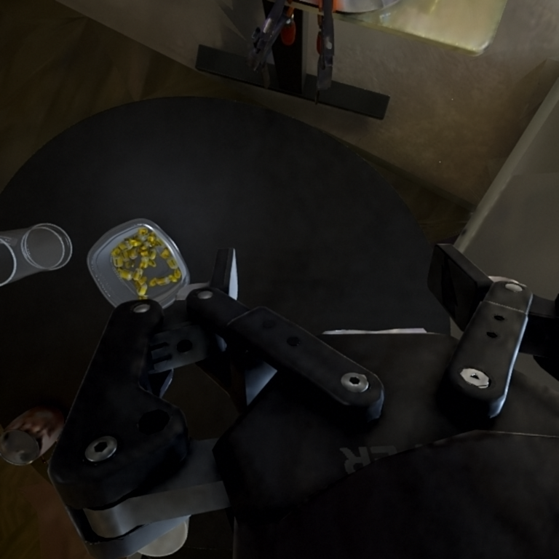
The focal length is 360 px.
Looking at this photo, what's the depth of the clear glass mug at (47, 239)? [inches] 26.8 in
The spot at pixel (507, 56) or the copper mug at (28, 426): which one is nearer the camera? the copper mug at (28, 426)
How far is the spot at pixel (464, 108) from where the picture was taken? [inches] 52.0 in
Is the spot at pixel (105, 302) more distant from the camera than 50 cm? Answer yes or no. yes
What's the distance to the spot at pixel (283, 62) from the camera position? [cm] 98.8 cm
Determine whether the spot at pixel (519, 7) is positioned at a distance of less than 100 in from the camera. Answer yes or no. yes
